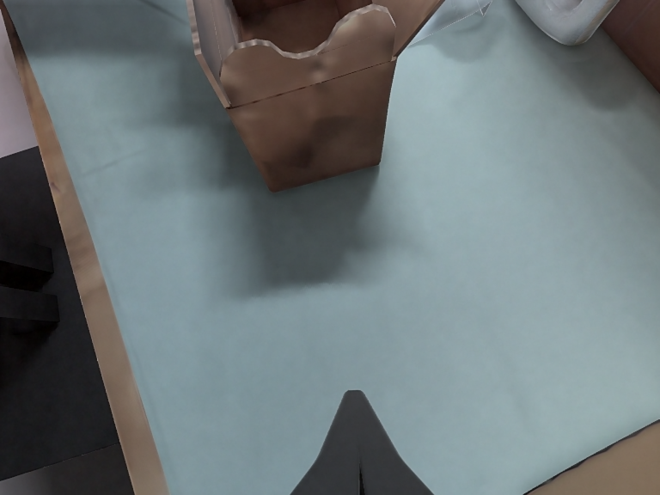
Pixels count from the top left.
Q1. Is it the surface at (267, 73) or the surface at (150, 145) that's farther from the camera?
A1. the surface at (150, 145)

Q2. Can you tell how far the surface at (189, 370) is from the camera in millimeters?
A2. about 358 mm

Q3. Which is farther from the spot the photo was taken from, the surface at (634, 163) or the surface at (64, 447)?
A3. the surface at (64, 447)

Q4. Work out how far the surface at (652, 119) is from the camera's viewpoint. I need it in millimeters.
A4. about 379 mm

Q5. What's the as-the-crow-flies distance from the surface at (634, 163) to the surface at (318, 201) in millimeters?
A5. about 300 mm

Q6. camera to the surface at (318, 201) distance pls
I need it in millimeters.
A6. about 387 mm

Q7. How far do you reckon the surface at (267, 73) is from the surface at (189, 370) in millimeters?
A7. about 264 mm

